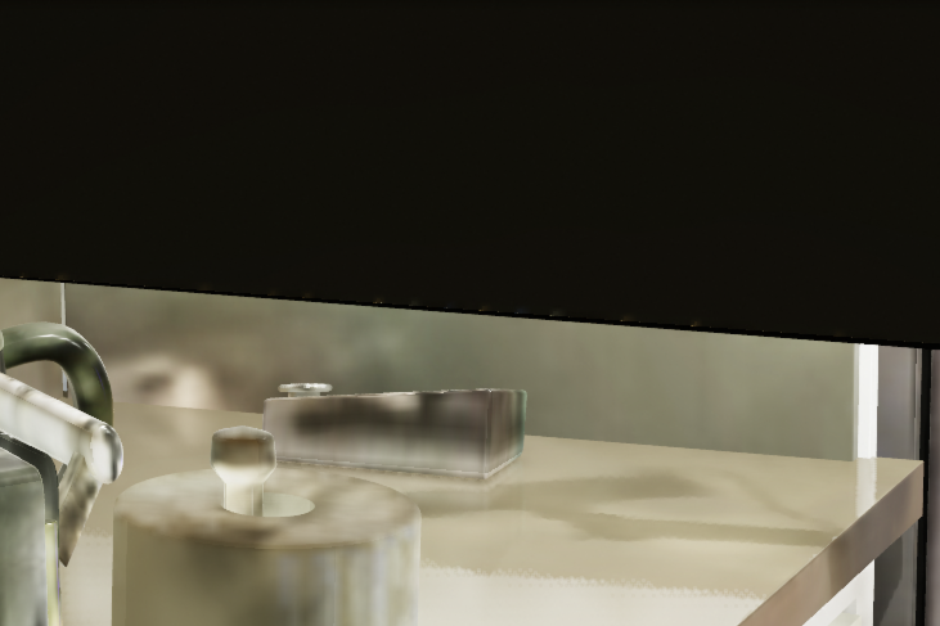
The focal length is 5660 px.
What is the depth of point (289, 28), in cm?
225.0
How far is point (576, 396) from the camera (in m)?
3.910
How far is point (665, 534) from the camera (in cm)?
366.2
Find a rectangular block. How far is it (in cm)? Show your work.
Location: (378, 433)
Edges: (393, 471), (395, 392)
Apparent size = √((395 − 393)² + (471 − 392)²) = 79 px
Actual size ≈ 5.5 cm
Depth = focal length × actual size / apparent size = 5660 × 5.5 / 79 = 394.1 cm
